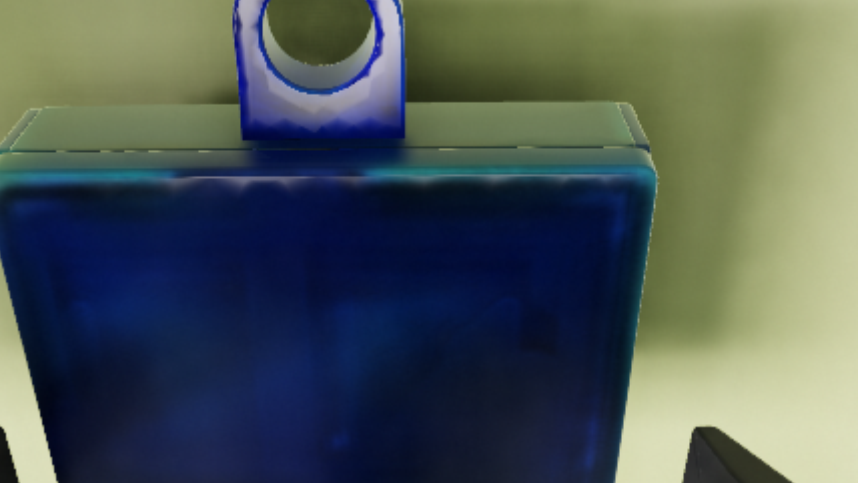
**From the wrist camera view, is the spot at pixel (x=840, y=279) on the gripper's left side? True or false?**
false

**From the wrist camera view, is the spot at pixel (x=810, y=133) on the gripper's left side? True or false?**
false

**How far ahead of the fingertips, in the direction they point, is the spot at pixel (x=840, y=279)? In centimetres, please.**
4.1 centimetres

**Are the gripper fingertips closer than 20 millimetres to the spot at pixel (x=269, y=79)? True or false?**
false

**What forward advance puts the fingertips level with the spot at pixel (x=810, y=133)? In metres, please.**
0.041 metres

